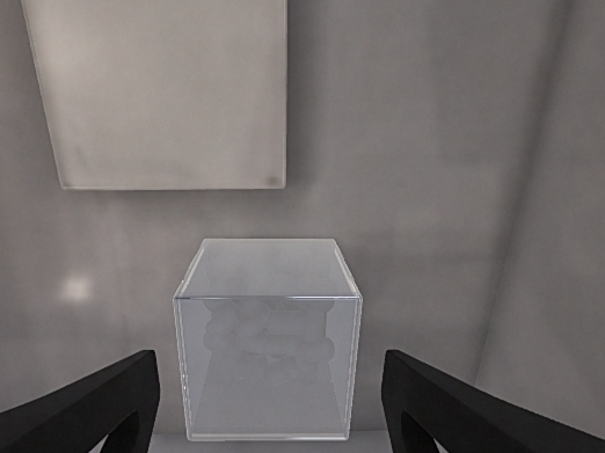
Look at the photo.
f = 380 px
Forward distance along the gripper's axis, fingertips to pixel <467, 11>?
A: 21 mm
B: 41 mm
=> B
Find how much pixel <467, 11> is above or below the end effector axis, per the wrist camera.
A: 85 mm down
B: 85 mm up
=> B
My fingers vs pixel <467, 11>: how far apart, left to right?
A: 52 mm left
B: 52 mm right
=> B
